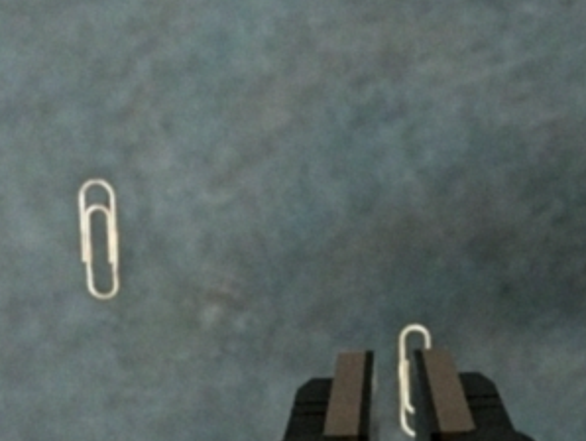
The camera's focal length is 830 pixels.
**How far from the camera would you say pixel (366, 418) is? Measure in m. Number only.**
0.124

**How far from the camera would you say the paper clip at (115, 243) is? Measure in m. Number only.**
0.198

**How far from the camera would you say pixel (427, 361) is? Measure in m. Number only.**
0.144

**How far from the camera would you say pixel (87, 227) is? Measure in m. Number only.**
0.197

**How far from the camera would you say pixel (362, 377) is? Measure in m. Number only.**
0.140

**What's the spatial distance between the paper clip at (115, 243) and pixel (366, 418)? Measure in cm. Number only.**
9.3

